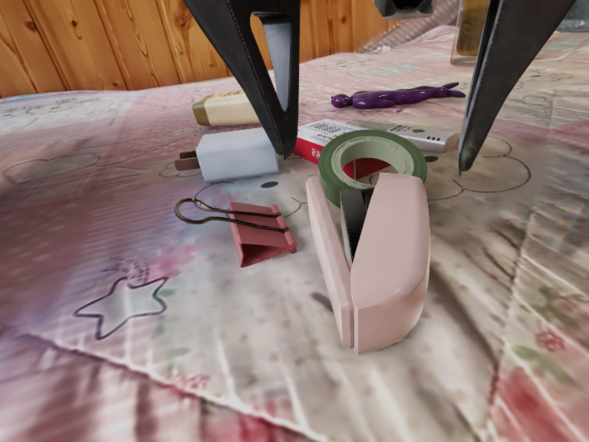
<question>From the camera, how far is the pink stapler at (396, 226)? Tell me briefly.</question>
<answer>About 8.5 centimetres from the camera.</answer>
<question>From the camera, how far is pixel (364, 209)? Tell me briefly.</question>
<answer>About 9.9 centimetres from the camera.</answer>
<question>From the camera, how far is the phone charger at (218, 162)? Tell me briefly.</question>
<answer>About 17.7 centimetres from the camera.</answer>
